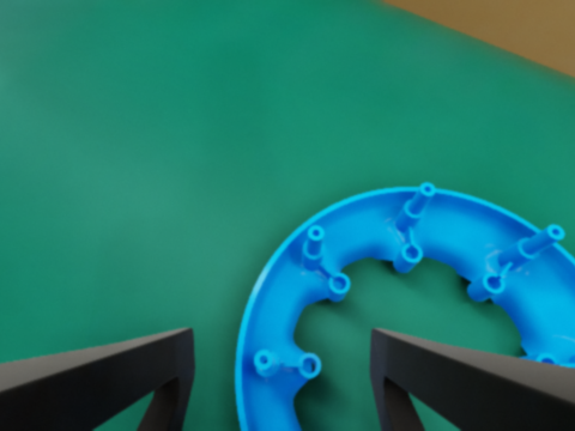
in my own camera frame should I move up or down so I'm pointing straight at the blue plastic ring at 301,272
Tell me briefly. Needs to go up.
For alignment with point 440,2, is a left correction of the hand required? no
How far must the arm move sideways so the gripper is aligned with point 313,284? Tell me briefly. 1.0 centimeters right to line up with point 313,284.
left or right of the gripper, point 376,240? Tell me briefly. Easy: right.
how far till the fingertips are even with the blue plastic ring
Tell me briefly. Still 2.5 centimeters.
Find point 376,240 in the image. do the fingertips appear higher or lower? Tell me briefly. In the image, the fingertips appear lower than point 376,240.
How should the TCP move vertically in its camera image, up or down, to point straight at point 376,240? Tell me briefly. Direction: up.
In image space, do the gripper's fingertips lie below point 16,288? Yes.
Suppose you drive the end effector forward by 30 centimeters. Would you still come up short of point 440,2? no
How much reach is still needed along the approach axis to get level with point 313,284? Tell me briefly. Close to 2.5 centimeters.
